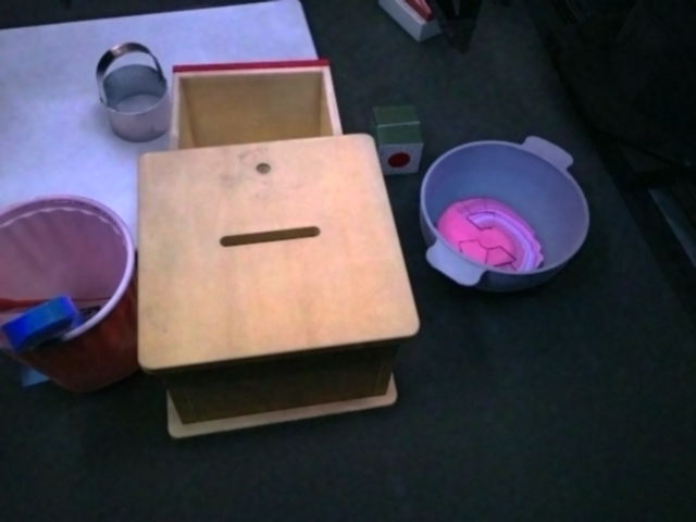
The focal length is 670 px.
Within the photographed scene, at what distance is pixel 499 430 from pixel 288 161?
0.23m

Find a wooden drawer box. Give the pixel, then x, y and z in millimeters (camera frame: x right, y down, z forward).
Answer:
[314, 330], at (-18, 37, 361)

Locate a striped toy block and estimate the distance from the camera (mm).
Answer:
(418,32), 652 mm

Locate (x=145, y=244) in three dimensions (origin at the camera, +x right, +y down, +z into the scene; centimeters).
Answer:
(-11.6, -1.0, 38.5)

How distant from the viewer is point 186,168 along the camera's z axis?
1.367ft

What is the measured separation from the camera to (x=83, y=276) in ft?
1.49

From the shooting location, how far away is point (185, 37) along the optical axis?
63.8cm

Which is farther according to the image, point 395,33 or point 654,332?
point 395,33

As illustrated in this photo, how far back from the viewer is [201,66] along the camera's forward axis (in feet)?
1.59

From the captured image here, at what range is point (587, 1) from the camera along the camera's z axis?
712 mm

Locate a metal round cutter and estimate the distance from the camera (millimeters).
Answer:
[150, 77], 576 millimeters

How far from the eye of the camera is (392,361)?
404mm

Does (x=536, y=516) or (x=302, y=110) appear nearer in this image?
(x=536, y=516)

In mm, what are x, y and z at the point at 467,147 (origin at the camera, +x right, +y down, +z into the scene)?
(91, -87, 515)

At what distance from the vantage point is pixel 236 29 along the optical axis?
2.127 feet

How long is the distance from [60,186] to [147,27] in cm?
20.0

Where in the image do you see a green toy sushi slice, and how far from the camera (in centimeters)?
[384, 115], 55.2 centimeters

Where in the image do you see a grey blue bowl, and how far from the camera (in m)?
[560, 201], 0.520 m

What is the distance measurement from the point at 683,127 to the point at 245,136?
1.192 feet

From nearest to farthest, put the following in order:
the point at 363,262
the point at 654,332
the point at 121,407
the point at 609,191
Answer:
the point at 363,262
the point at 121,407
the point at 654,332
the point at 609,191

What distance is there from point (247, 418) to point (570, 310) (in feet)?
0.82

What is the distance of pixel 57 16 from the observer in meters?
0.65
